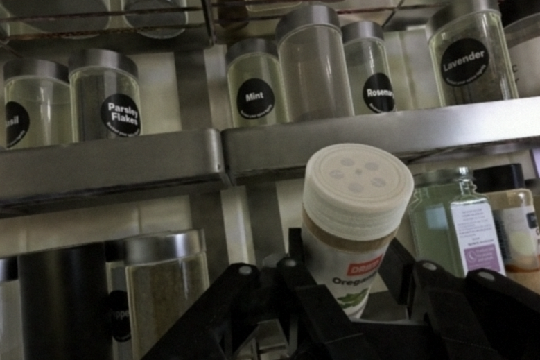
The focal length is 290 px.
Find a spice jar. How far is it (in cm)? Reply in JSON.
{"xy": [312, 65], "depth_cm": 17.6}
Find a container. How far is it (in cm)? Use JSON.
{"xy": [355, 200], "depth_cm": 10.7}
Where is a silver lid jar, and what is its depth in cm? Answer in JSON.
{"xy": [480, 52], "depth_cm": 18.6}
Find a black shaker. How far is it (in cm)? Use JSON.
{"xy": [58, 343], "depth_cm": 14.9}
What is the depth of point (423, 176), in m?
0.214
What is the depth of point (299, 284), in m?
0.105
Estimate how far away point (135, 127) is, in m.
0.201
